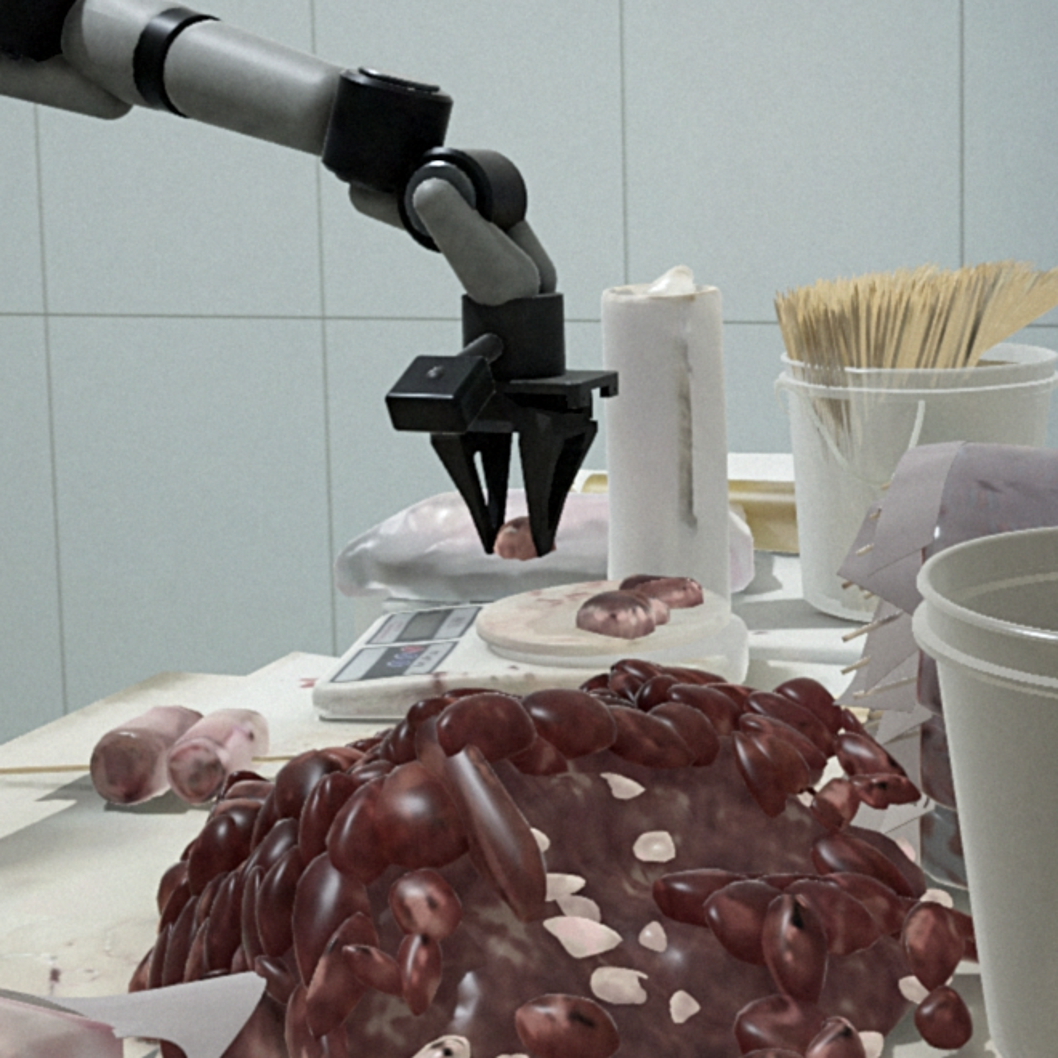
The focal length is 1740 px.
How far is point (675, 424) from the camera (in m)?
1.10
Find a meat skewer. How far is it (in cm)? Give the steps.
Pixel: (185, 754)
Edge pixels: (129, 720), (129, 804)
Span in pixels = 804 - 720 = 84 px
Actual span ≈ 3.9 cm
Depth = focal length · actual span / span in pixels = 1740 · 3.9 / 84 = 80.8 cm
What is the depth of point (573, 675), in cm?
93.6
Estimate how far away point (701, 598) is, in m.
1.02
